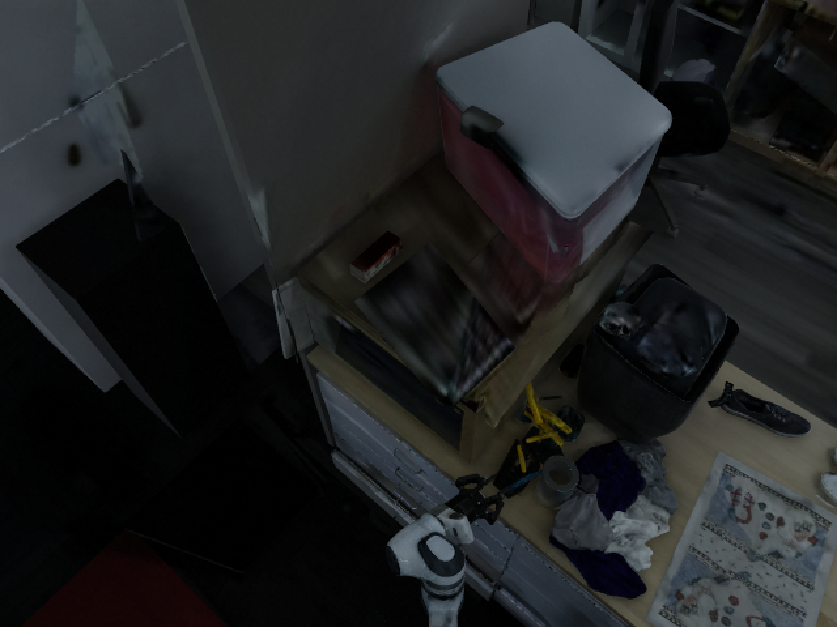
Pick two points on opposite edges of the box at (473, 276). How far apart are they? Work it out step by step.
Actual size ~ 67.7 cm
Opposite edges: (383, 199), (564, 354)
Apparent size = sqrt((564 - 383)**2 + (354 - 199)**2) = 238 px
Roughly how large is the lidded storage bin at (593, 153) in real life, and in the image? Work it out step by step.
Actual size ~ 60.7 cm
Opposite edges: (463, 57), (627, 215)
Apparent size = sqrt((627 - 463)**2 + (215 - 57)**2) = 228 px
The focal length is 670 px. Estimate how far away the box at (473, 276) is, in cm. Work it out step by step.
Distance from the camera = focal length * actual size / apparent size = 670 * 67.7 / 238 = 190.6 cm
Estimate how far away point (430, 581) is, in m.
1.452
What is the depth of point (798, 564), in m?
1.684
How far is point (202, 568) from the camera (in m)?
2.499
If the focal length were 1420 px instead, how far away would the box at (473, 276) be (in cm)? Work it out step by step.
Distance from the camera = focal length * actual size / apparent size = 1420 * 67.7 / 238 = 403.9 cm
